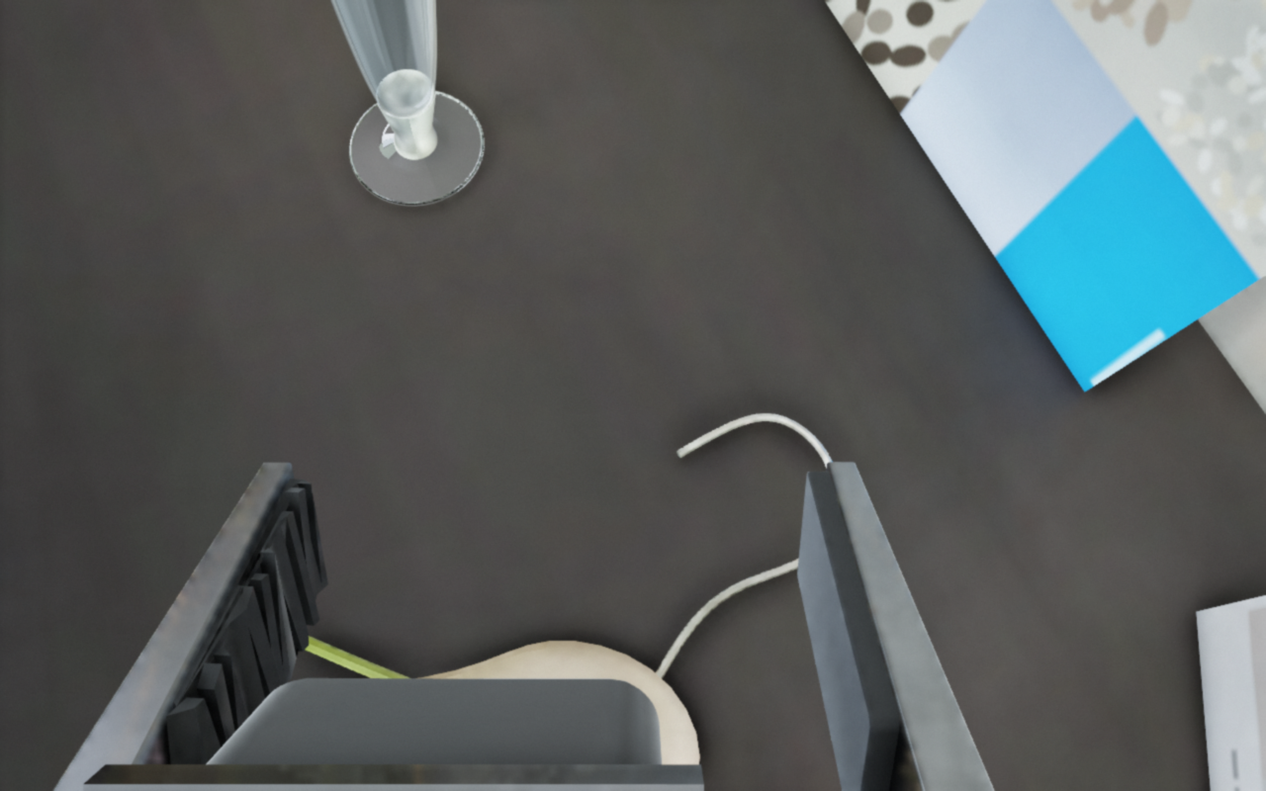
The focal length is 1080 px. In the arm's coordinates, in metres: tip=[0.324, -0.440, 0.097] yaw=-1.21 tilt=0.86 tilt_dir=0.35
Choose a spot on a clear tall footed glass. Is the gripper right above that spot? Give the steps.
Clear tall footed glass: at (398, 45)
Where the gripper would land: (593, 657)
Gap right in the image: about -0.056 m
Gap up in the image: about 0.165 m
Image right, in the arm's axes = (cos(yaw), sin(yaw)) = (cos(-1.21), sin(-1.21)) = (0.353, -0.936)
Image up, in the arm's axes = (-sin(yaw), cos(yaw)) = (0.936, 0.353)
Move = gap right * image right + gap up * image up = -0.056 * (0.353, -0.936) + 0.165 * (0.936, 0.353) = (0.135, 0.111) m
Goal = tip + move = (0.324, -0.440) + (0.135, 0.111) = (0.459, -0.329) m
Length of the move = sqrt(0.135^2 + 0.111^2) = 0.175 m
Lined up (within 0.02 m)? 0.175 >= 0.02, so no
